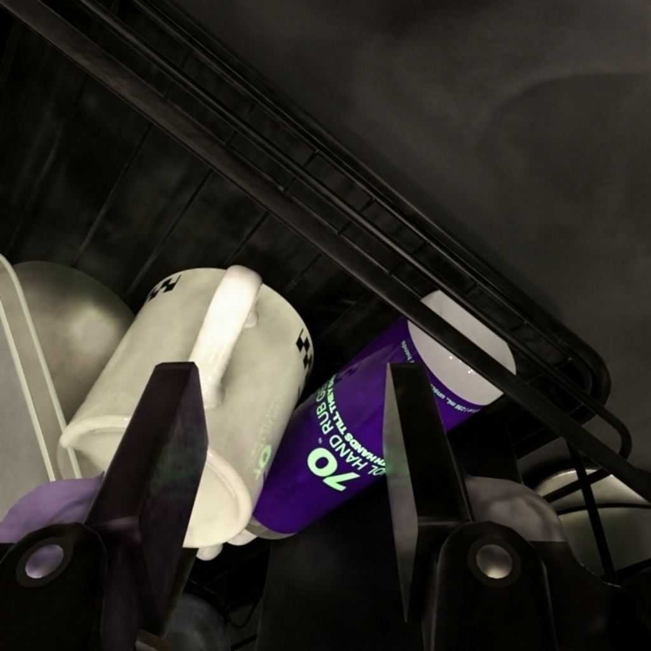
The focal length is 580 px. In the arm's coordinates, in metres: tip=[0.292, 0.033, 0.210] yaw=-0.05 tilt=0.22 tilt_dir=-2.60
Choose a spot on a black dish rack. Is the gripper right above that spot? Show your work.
Black dish rack: at (281, 200)
Going straight down, the gripper lands at: (386, 110)
Gap right in the picture: about -0.014 m
Gap up in the picture: about 0.014 m, ignoring height (the point only appears below the landing spot because of the viewpoint)
Picture right, in the arm's axes = (cos(yaw), sin(yaw)) = (cos(-0.05), sin(-0.05)) = (0.999, -0.050)
Picture up, in the arm's axes = (-sin(yaw), cos(yaw)) = (0.050, 0.999)
Move = gap right * picture right + gap up * picture up = -0.014 * (0.999, -0.050) + 0.014 * (0.050, 0.999) = (-0.013, 0.015) m
Goal = tip + move = (0.292, 0.033) + (-0.013, 0.015) = (0.279, 0.048) m
Distance to move = sqrt((-0.013)^2 + 0.015^2) = 0.01985 m
Lined up (within 0.02 m)? 0.01985 < 0.02, so yes
